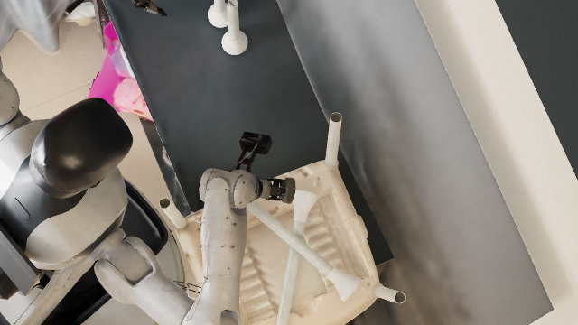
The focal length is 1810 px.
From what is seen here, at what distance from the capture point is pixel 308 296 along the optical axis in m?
4.293

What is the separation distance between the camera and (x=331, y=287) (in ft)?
14.218

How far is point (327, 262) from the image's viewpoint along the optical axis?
4266 mm

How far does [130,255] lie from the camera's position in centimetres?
404.6

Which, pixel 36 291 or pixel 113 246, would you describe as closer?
pixel 113 246

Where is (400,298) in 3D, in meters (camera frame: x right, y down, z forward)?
(0.256, 0.312, 4.152)

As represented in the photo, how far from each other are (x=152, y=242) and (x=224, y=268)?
124.5 centimetres

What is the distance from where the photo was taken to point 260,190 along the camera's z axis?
13.314ft

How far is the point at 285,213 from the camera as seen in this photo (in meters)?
4.378

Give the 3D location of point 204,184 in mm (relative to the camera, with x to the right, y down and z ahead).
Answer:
(-184, 48, 3938)

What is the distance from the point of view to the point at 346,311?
429.2 centimetres

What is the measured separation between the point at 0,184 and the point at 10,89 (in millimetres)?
227

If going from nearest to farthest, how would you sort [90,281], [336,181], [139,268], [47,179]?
1. [47,179]
2. [139,268]
3. [336,181]
4. [90,281]

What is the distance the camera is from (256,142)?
160.53 inches

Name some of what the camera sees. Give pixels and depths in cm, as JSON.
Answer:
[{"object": "white leg segment", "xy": [291, 273], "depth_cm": 427.5}]

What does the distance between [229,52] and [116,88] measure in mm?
709

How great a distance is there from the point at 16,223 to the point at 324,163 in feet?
2.553

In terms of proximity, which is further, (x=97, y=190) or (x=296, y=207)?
(x=296, y=207)
